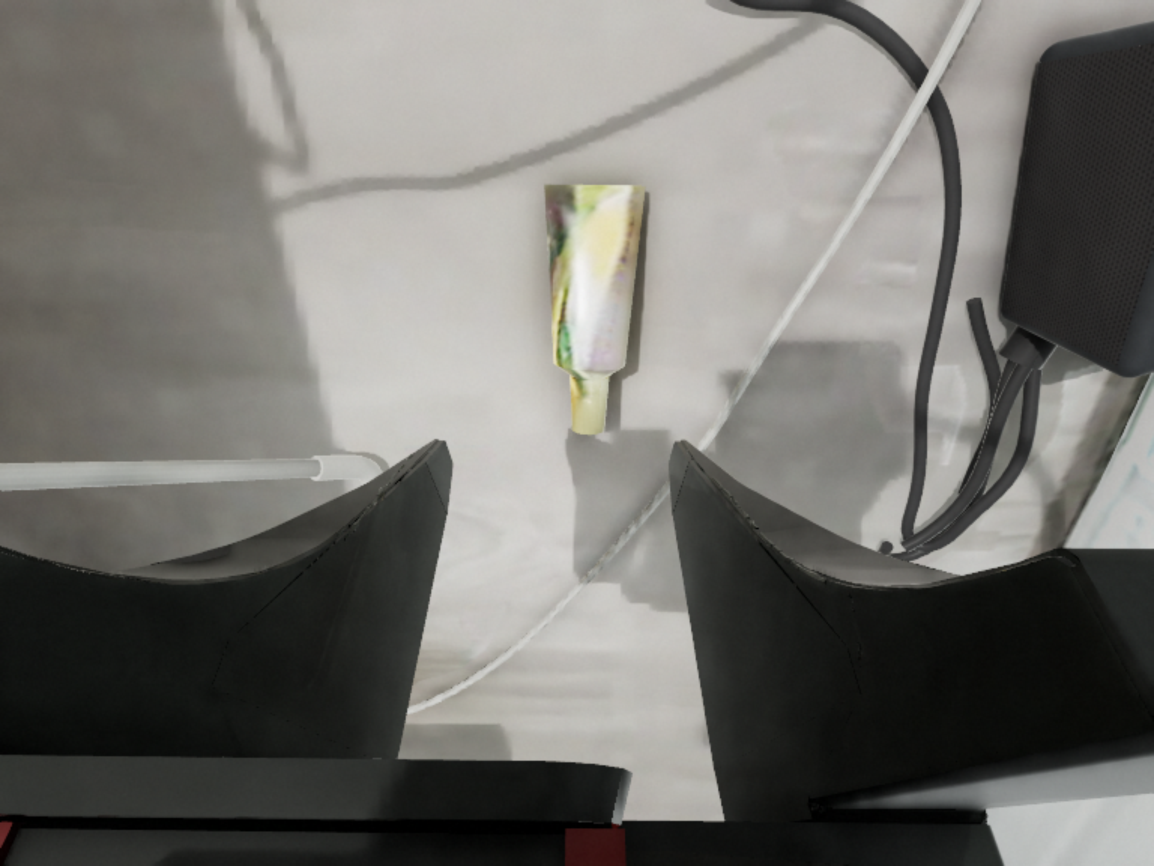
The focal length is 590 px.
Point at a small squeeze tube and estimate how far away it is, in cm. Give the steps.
Pixel: (594, 323)
Edge pixels: (595, 185), (595, 434)
Size in the image = 434 - 185 = 249 px
Physical size ~ 8.2 cm
Distance from the camera = focal length * physical size / size in the image = 590 * 8.2 / 249 = 19.4 cm
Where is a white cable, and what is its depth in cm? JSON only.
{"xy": [909, 119], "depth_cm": 17.3}
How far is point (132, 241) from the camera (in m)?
0.207
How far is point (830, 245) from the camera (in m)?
0.197
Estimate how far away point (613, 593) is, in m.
0.277
